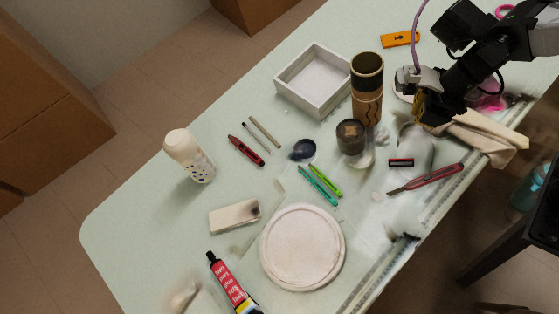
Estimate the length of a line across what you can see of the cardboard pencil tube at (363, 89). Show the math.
Actual size: about 6.4 cm
Endpoints: (351, 89), (382, 89)
Size in pixels = 382 - 351 = 31 px
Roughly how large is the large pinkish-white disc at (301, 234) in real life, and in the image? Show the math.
Actual size: about 18.2 cm
Endpoints: (301, 204), (301, 292)
Size in pixels = 292 - 204 = 88 px
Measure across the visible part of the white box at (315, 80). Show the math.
Actual size: about 17.4 cm
Endpoints: (293, 103), (342, 55)
Size in pixels = sqrt((342 - 293)^2 + (103 - 55)^2) = 69 px
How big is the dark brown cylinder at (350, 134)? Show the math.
Actual size: about 8.6 cm
Endpoints: (349, 118), (352, 156)
Size in pixels = sqrt((352 - 349)^2 + (156 - 118)^2) = 38 px
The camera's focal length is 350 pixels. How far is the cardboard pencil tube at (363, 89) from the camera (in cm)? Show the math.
Depth = focal length * actual size / size in pixels = 350 * 6.4 / 31 = 72.3 cm
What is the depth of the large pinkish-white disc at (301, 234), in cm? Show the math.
Depth = focal length * actual size / size in pixels = 350 * 18.2 / 88 = 72.4 cm
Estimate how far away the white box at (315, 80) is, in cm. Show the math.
Depth = focal length * actual size / size in pixels = 350 * 17.4 / 69 = 88.3 cm
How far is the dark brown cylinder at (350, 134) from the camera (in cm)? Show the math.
Depth = focal length * actual size / size in pixels = 350 * 8.6 / 38 = 79.2 cm
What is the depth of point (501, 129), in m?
0.742
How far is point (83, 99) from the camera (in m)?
1.971
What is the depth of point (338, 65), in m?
0.921
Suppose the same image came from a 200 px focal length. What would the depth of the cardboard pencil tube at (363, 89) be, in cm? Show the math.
Depth = focal length * actual size / size in pixels = 200 * 6.4 / 31 = 41.3 cm
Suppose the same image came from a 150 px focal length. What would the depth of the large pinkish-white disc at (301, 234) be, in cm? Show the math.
Depth = focal length * actual size / size in pixels = 150 * 18.2 / 88 = 31.0 cm
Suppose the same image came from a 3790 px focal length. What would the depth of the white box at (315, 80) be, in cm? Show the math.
Depth = focal length * actual size / size in pixels = 3790 * 17.4 / 69 = 955.7 cm
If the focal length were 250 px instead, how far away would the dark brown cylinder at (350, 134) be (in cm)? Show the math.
Depth = focal length * actual size / size in pixels = 250 * 8.6 / 38 = 56.6 cm
